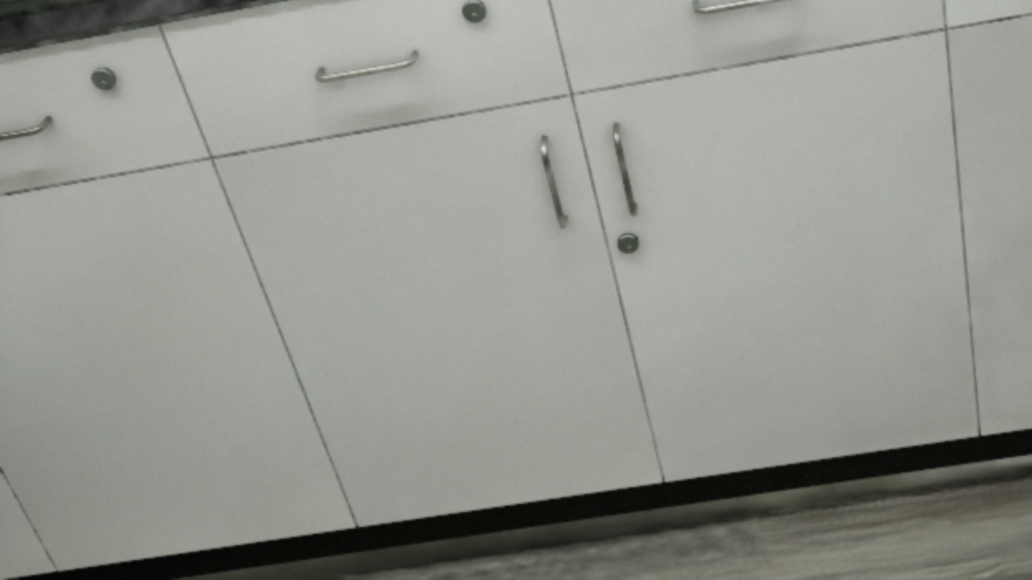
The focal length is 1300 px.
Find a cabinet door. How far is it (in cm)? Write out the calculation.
Pixel: (721, 186)
Edges: (619, 291), (960, 232)
Apparent span = sqrt((960 - 619)**2 + (291 - 232)**2) = 346 px
Actual span ~ 39.4 cm
Depth = focal length * actual span / apparent span = 1300 * 39.4 / 346 = 148.0 cm
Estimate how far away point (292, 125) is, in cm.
141.0
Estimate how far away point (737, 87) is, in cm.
138.8
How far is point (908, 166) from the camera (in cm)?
143.4
